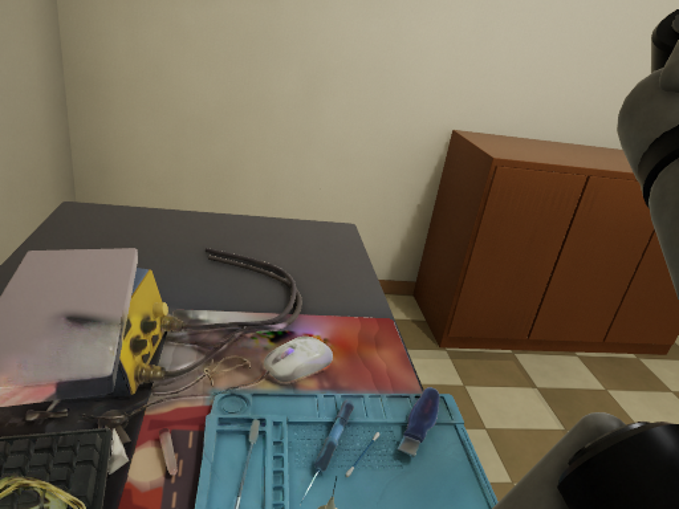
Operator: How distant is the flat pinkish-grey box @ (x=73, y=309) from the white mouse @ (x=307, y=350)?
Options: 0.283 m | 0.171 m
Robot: 0.283 m
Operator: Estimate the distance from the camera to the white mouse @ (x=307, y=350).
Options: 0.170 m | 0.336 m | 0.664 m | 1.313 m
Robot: 0.664 m
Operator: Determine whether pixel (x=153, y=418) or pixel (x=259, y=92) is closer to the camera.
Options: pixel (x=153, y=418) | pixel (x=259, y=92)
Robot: pixel (x=153, y=418)
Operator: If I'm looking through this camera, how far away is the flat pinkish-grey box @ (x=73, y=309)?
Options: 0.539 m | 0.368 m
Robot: 0.539 m
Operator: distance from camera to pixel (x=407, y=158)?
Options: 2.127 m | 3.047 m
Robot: 2.127 m
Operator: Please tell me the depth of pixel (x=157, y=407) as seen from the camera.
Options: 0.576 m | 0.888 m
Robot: 0.576 m
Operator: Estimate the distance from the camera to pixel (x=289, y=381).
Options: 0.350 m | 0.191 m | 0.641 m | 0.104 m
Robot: 0.641 m
